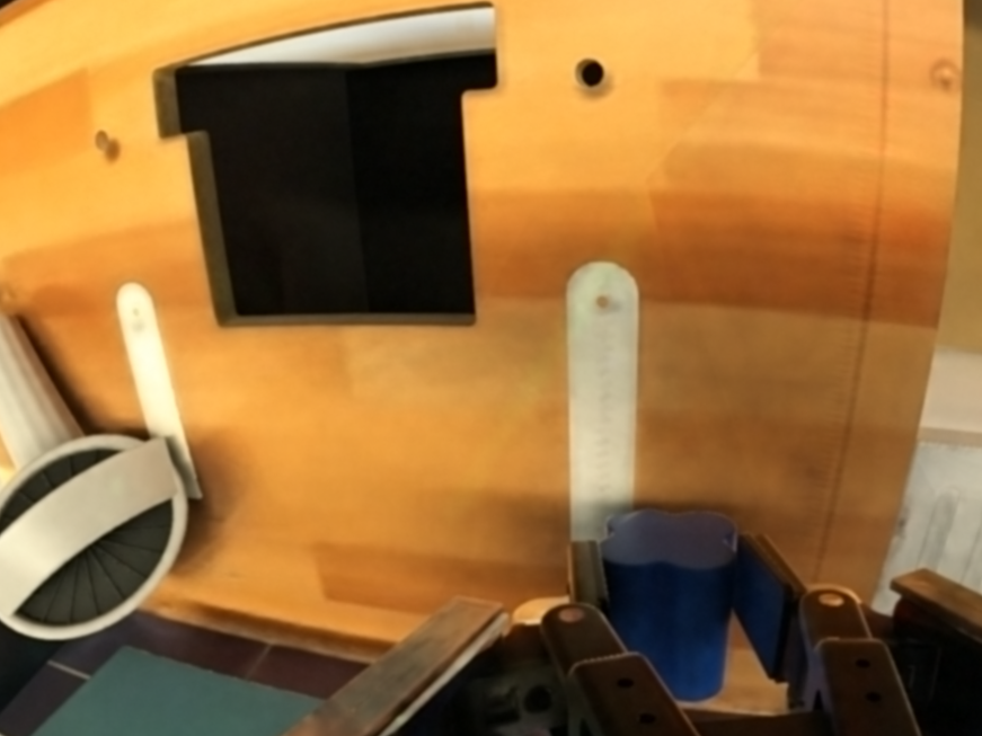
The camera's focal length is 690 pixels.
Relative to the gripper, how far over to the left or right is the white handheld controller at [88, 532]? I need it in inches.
Left 7.3 inches
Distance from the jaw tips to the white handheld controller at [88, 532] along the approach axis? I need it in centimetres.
Roughly 2.4 centimetres
